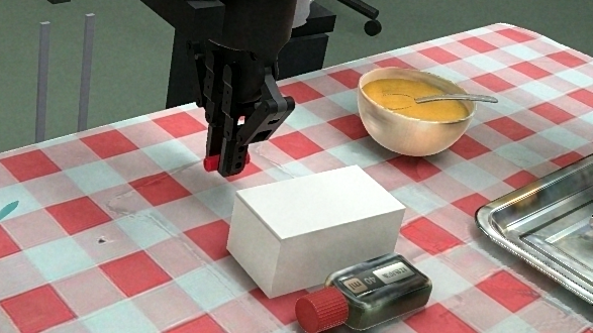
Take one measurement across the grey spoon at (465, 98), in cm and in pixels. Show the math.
Actual size ≈ 8.0 cm
Endpoints: (414, 99), (495, 98)
Size in pixels = sqrt((495 - 414)^2 + (99 - 98)^2) = 81 px
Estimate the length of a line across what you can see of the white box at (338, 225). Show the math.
Actual size ≈ 13.9 cm
Endpoints: (227, 250), (404, 211)
Size in pixels = sqrt((404 - 227)^2 + (250 - 211)^2) = 181 px
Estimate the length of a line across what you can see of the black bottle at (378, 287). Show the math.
Actual size ≈ 4.6 cm
Endpoints: (368, 260), (390, 319)
Size in pixels = sqrt((390 - 368)^2 + (319 - 260)^2) = 63 px
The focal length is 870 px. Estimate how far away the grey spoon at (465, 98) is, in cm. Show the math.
Depth = focal length * actual size / size in pixels = 870 * 8.0 / 81 = 85.9 cm
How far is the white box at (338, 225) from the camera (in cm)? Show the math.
Depth = focal length * actual size / size in pixels = 870 * 13.9 / 181 = 66.8 cm
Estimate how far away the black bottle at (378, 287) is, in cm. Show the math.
Depth = focal length * actual size / size in pixels = 870 * 4.6 / 63 = 63.5 cm
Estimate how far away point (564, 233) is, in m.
0.761
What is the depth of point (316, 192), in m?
0.671
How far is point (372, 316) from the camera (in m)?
0.610
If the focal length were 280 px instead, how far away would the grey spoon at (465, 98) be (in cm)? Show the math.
Depth = focal length * actual size / size in pixels = 280 * 8.0 / 81 = 27.7 cm
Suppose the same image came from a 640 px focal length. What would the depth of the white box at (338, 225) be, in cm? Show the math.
Depth = focal length * actual size / size in pixels = 640 * 13.9 / 181 = 49.1 cm
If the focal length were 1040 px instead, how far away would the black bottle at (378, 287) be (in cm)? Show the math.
Depth = focal length * actual size / size in pixels = 1040 * 4.6 / 63 = 75.9 cm
